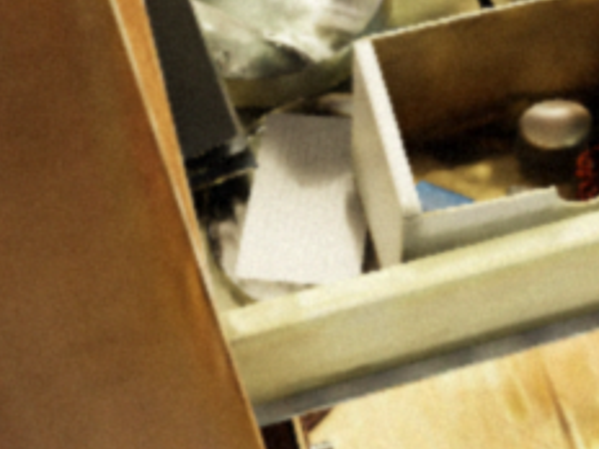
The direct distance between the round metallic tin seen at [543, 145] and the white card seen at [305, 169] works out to 105 millimeters.
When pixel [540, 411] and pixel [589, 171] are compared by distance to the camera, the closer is pixel [589, 171].
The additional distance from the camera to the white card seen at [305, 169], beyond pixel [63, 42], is 318 millimeters.
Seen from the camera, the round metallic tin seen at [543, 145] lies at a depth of 635 millimeters.
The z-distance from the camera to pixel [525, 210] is 562 millimeters.
